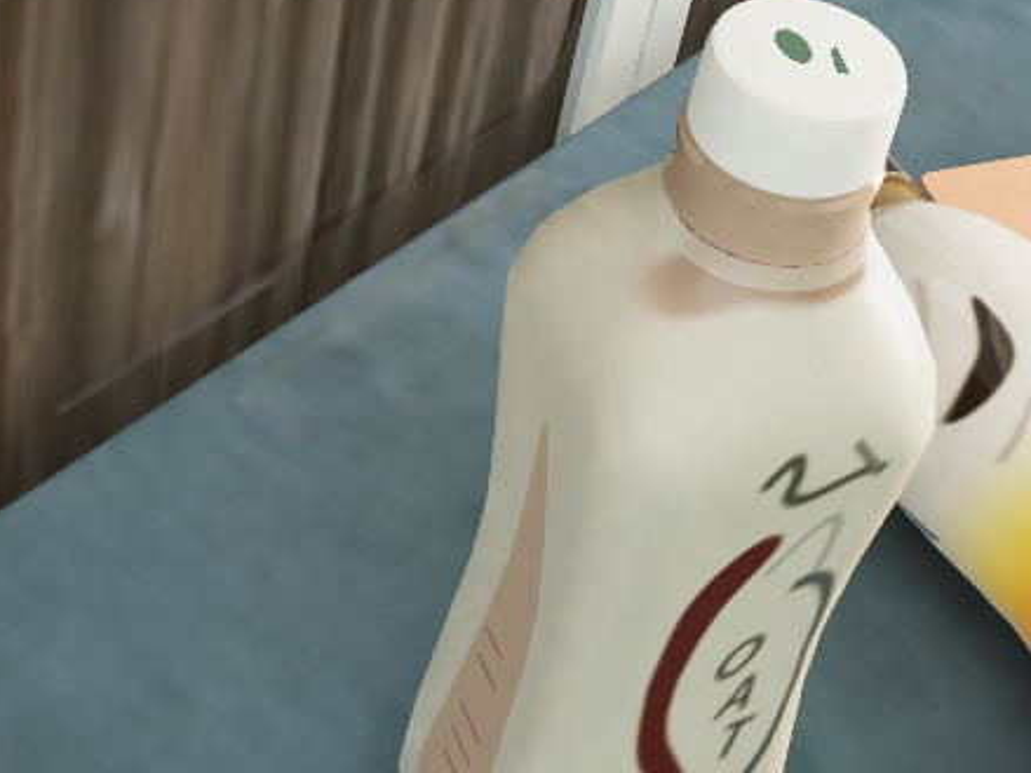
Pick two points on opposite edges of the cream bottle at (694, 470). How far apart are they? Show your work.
Actual size ≈ 6.8 cm
Opposite edges: (496, 426), (887, 513)
Apparent size = √((887 - 496)² + (513 - 426)²) = 401 px
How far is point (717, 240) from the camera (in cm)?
38.8
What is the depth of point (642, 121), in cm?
71.0
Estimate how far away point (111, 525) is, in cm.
56.6
